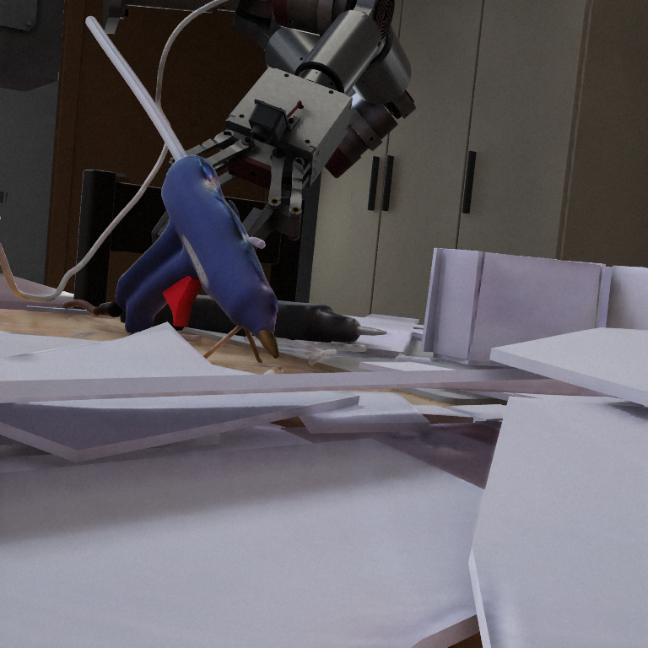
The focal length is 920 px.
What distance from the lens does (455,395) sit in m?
0.373

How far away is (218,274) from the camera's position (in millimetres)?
422

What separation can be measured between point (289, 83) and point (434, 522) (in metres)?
0.686

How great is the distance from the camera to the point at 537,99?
2.488 meters

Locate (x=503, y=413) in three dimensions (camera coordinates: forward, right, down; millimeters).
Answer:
(338, 66, 33)

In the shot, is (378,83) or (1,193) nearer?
(378,83)

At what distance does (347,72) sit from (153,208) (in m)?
0.360

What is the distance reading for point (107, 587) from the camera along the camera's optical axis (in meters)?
0.125

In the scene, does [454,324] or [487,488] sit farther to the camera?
[454,324]

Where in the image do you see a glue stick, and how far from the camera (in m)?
(175, 148), 0.480 m

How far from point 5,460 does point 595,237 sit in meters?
2.425

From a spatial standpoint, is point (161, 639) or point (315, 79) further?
point (315, 79)

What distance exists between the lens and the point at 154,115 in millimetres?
500

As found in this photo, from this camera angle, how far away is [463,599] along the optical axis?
0.128 m

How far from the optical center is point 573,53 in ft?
7.829

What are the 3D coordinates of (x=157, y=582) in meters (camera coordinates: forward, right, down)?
(0.128, -0.023, 0.036)

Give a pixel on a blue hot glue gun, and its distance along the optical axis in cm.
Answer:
[204,248], 43.2 cm

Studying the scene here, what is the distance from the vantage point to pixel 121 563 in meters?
0.133

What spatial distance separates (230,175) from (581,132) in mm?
1833
